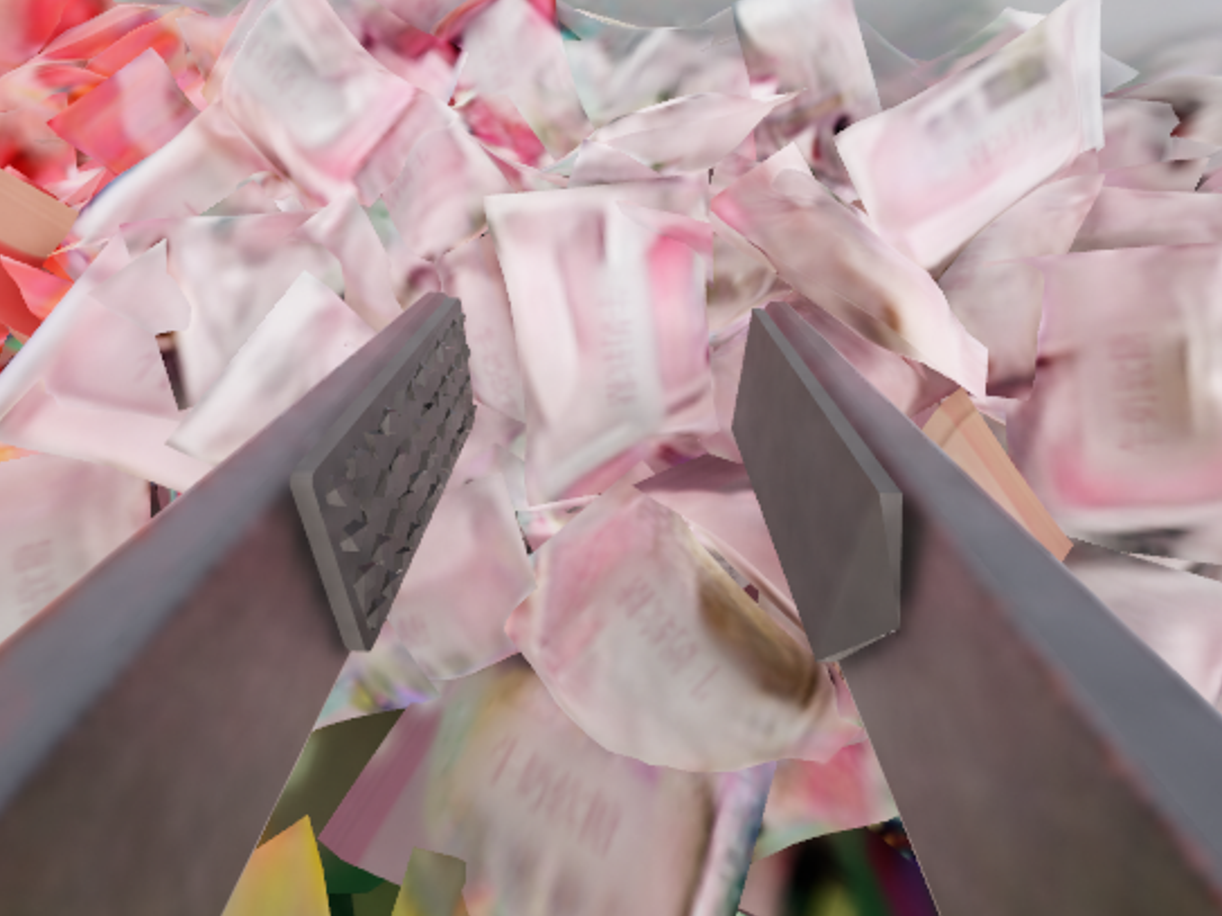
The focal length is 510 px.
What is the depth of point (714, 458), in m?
0.112
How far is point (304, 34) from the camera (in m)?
0.117
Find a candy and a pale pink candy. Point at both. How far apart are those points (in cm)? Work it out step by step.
Candy: at (34, 88), depth ~ 16.0 cm
Pale pink candy: at (588, 419), depth ~ 10.6 cm
Difference across the image ~ 20.2 cm
Depth difference = 16.0 - 10.6 = 5.4 cm
Total distance = sqrt(difference across the image**2 + depth difference**2) = sqrt(20.2**2 + 5.4**2) = 20.9 cm
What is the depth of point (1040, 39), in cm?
11.4
